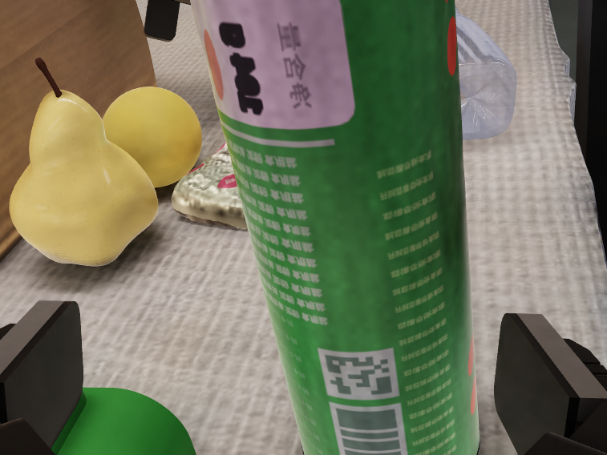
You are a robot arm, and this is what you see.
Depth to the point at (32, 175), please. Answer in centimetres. 37
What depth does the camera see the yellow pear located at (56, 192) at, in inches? 14
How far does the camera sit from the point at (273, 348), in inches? 13
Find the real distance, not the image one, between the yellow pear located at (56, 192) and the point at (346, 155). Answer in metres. 0.24
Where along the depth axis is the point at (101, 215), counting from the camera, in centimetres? 37
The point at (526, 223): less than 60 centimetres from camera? yep
